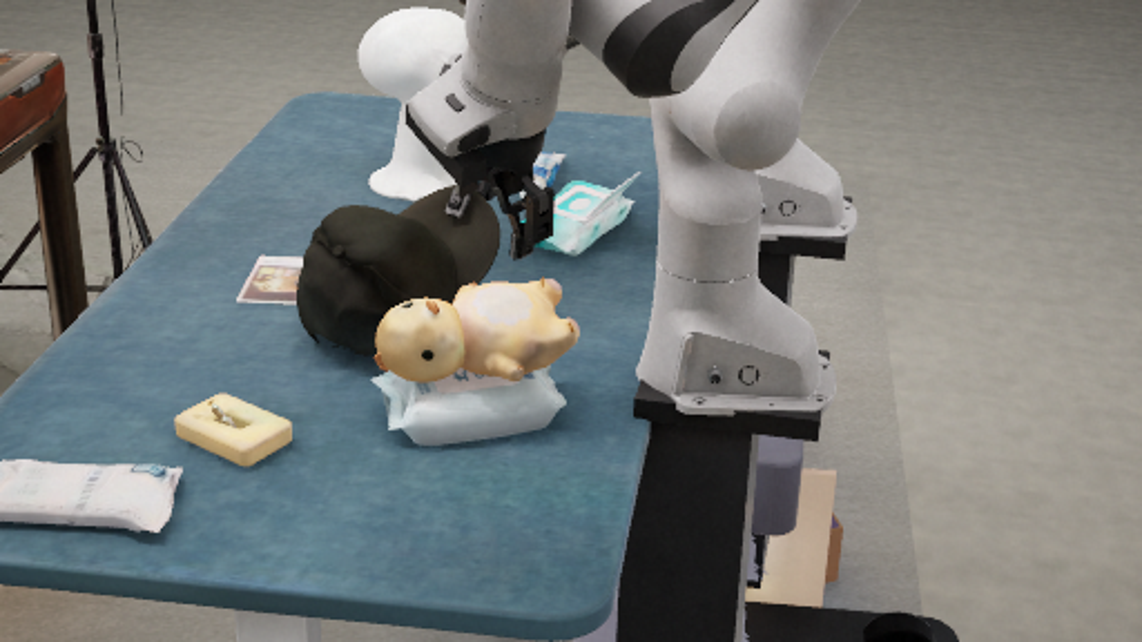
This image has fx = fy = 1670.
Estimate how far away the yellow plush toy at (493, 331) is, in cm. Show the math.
True size ≈ 21.3 cm
Opposite edges: (376, 343), (577, 324)
Size in pixels = √((577 − 376)² + (343 − 324)²) = 202 px
Distance = focal length × true size / size in pixels = 1670 × 21.3 / 202 = 176.1 cm
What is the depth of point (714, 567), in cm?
191.5
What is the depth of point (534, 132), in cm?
145.9
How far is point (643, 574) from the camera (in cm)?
193.8
